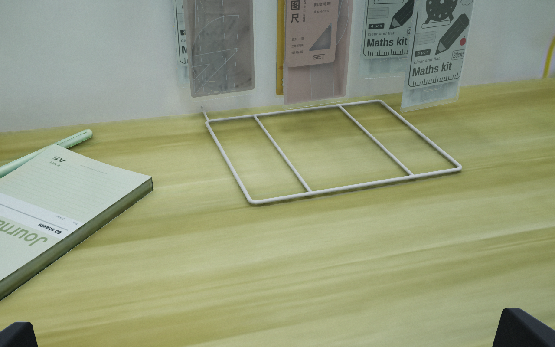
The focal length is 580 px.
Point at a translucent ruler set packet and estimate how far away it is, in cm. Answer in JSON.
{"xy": [219, 52], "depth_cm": 67.1}
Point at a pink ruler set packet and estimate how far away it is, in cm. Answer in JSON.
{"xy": [331, 27], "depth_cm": 64.5}
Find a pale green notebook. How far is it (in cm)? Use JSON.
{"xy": [42, 217], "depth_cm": 53.9}
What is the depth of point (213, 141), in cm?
71.7
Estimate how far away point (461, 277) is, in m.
0.501
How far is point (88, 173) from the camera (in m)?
0.613
